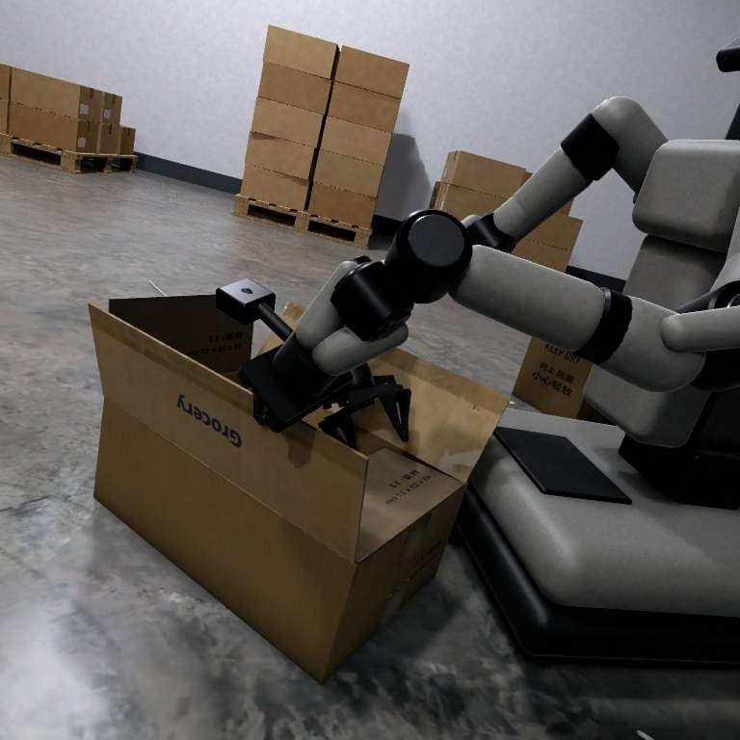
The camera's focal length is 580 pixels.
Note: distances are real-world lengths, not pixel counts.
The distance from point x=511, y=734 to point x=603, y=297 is 52 cm.
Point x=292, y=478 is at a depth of 62 cm.
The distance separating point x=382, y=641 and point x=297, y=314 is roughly 57 cm.
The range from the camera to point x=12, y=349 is 128 cm.
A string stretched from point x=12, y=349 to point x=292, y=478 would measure 97 cm.
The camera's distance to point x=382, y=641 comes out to 76 cm.
